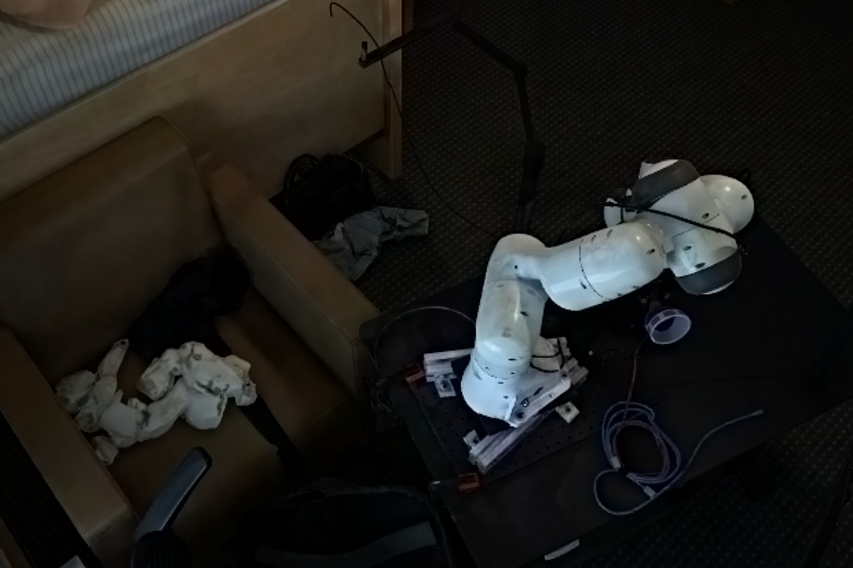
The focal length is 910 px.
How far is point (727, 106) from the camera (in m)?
3.419
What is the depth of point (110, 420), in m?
2.123
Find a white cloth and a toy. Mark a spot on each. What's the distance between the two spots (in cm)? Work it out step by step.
White cloth: at (197, 403), depth ≈ 214.0 cm
Toy: at (663, 328), depth ≈ 197.7 cm
Offset across the image ≈ 106.8 cm
Depth offset = 214.0 − 197.7 = 16.3 cm
Total distance = √(offset across the image² + depth offset²) = √(106.8² + 16.3²) = 108.0 cm
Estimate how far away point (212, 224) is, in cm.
235.5
